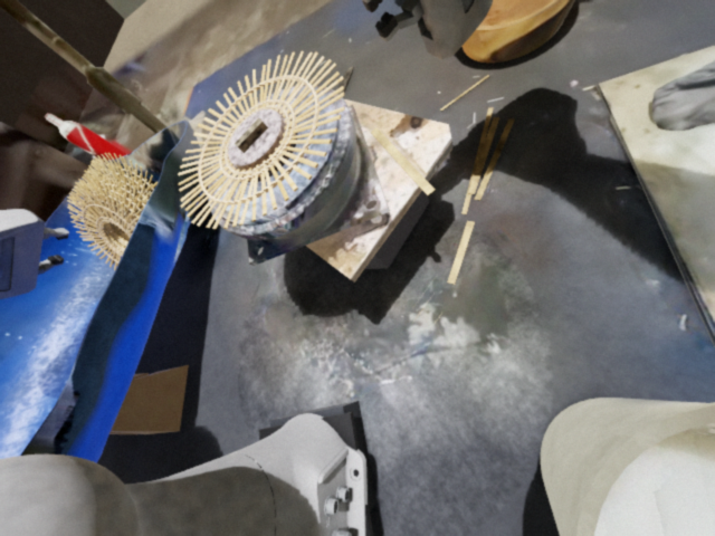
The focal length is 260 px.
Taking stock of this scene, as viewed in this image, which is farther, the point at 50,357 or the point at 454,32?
the point at 50,357

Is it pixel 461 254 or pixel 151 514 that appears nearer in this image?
pixel 151 514

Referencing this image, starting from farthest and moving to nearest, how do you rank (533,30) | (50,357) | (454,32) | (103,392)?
(50,357), (533,30), (103,392), (454,32)

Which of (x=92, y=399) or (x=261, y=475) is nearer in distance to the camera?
(x=261, y=475)

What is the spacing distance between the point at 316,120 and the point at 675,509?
53.6 cm

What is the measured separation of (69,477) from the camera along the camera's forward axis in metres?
0.12

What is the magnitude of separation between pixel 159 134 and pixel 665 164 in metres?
1.03

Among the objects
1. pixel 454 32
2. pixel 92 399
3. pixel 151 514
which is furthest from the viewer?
pixel 92 399

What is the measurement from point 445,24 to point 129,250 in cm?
59.4

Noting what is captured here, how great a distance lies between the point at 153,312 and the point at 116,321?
0.11m

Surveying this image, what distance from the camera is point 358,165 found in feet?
1.18

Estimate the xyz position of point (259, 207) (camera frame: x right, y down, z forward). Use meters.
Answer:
(-0.117, -0.073, 0.308)

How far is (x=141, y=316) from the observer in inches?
19.43

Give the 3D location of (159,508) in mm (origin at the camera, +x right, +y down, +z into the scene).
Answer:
(-131, 159, 171)

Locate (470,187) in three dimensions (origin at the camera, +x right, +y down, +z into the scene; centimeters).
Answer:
(21.4, -15.3, 48.8)

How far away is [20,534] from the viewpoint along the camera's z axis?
0.303 ft

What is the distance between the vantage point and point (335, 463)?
1.072ft

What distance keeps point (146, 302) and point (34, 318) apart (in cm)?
46.2

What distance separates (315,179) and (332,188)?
21mm

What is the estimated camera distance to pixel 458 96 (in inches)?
22.29

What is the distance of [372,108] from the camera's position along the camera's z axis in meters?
0.42

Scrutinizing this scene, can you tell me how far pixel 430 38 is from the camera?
12.33 inches

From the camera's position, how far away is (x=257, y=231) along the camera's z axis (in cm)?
31.0
